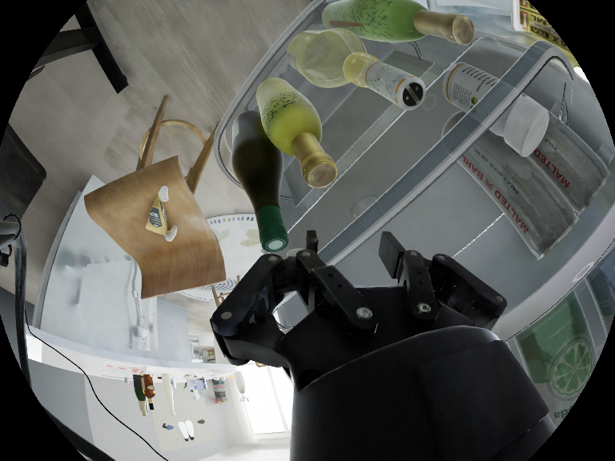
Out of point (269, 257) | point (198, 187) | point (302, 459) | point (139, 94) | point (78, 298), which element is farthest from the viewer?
point (198, 187)

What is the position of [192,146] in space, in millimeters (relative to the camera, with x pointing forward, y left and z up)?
(951, 582, 424)

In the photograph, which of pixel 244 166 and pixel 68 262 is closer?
pixel 244 166

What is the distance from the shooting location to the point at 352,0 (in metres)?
0.158

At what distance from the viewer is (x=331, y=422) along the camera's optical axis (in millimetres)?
32

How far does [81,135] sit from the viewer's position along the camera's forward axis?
23.66 inches

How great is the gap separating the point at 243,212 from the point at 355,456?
1.482 metres

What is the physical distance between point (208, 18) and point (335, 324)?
1045 mm

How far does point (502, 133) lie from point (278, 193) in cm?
23.0

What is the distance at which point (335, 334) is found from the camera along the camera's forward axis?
73mm

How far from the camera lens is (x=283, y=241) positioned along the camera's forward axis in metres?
0.209

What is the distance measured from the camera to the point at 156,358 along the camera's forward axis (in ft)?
2.505

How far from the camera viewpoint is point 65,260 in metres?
0.510

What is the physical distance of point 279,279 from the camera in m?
0.117

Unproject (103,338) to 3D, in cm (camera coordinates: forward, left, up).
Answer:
(55.3, 85.4, -45.5)

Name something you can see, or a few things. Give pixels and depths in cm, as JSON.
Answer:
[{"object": "dark wine bottle", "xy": [255, 165], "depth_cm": 24.9}, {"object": "pale yellow bottle", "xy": [323, 63], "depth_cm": 19.0}, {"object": "wooden stool", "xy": [172, 268], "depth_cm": 66.2}]

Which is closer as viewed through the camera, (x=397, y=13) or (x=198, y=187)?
(x=397, y=13)

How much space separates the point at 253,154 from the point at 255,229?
4.505 ft
